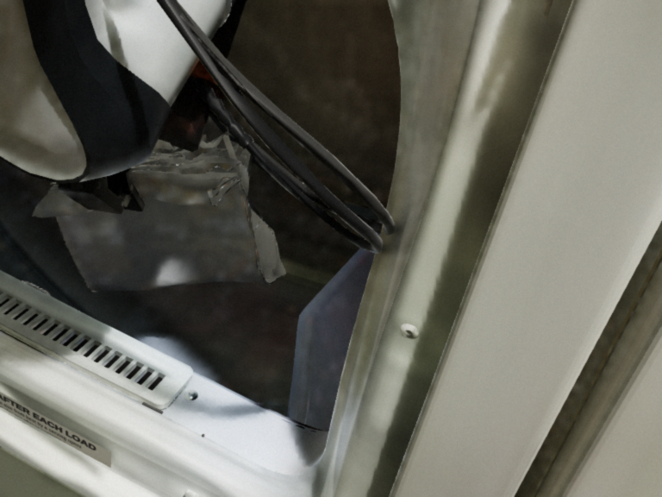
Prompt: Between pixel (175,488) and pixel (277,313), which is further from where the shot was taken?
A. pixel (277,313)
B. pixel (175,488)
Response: A. pixel (277,313)

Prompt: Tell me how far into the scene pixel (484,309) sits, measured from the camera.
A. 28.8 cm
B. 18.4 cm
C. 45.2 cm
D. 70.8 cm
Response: A. 28.8 cm

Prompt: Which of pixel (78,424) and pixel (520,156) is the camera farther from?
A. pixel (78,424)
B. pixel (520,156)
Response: A. pixel (78,424)

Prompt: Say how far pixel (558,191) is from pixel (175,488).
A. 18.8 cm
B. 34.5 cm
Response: B. 34.5 cm

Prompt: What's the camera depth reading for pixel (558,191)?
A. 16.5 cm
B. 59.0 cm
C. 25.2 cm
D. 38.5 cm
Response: C. 25.2 cm

